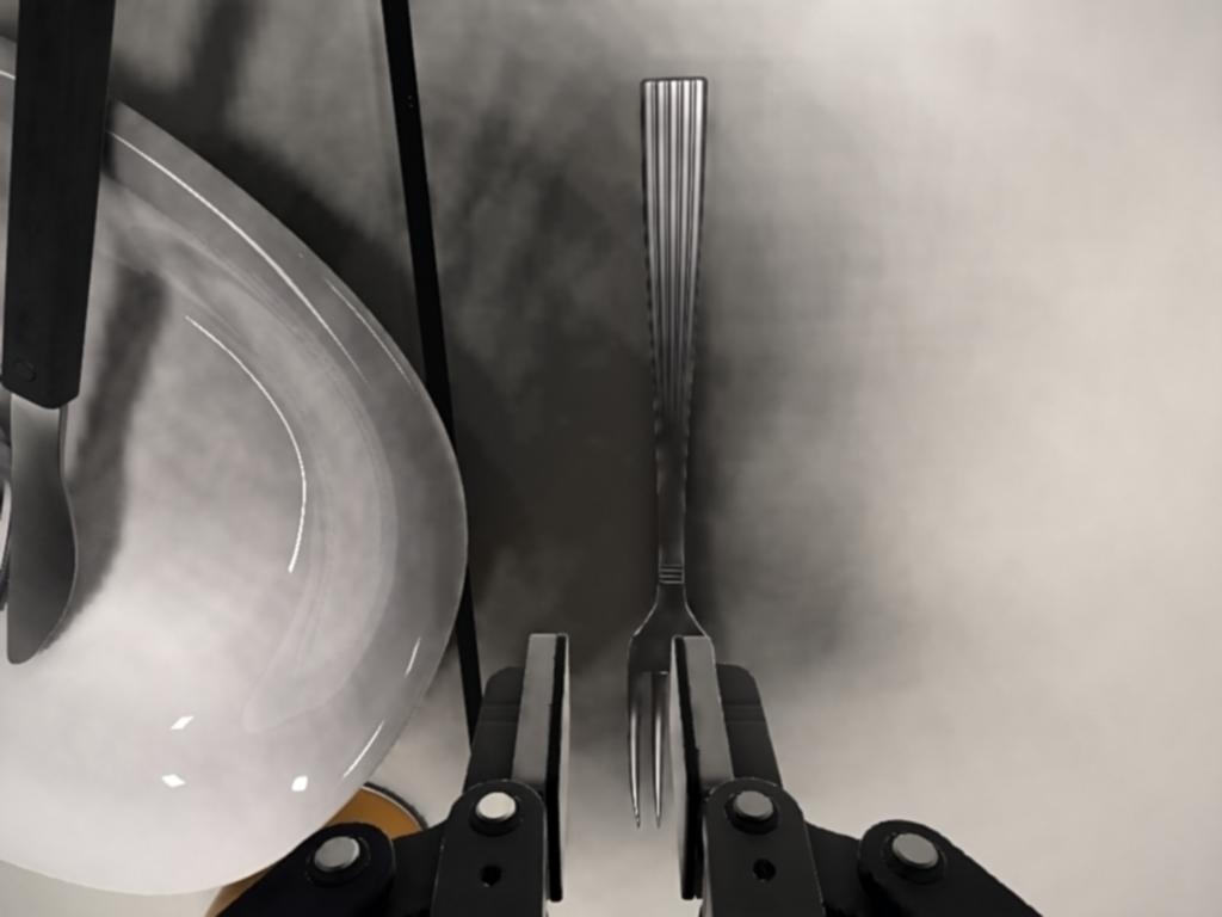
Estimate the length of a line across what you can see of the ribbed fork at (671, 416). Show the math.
Actual size ≈ 15.7 cm
Opposite edges: (666, 691), (679, 77)
Size in the image = √((679 - 666)² + (691 - 77)²) = 614 px
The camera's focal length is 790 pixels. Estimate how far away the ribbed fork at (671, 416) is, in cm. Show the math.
Depth = focal length × actual size / size in the image = 790 × 15.7 / 614 = 20.2 cm
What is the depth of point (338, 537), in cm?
20.6
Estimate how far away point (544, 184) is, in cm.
17.8
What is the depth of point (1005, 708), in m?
0.221
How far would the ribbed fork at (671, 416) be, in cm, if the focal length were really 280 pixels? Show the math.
Depth = focal length × actual size / size in the image = 280 × 15.7 / 614 = 7.2 cm
